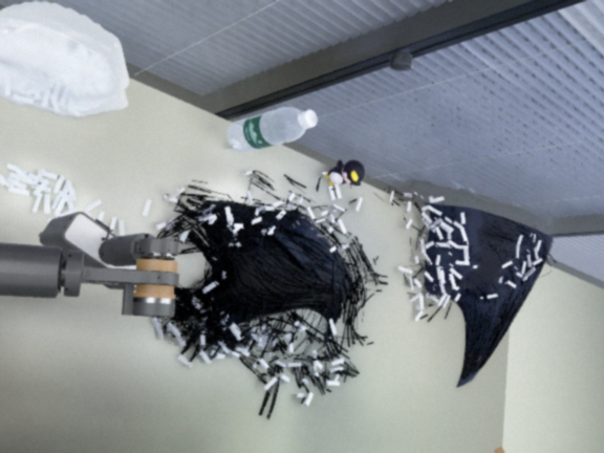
the point at x=327, y=390 or the clear plastic water bottle near x=263, y=127 farther away	point at x=327, y=390
the penguin figurine near x=338, y=174 z distance from camera (inches)	56.8
camera-to-point at x=200, y=202 distance (inches)	47.1
farthest of the point at x=72, y=451 and the point at x=473, y=238	point at x=473, y=238
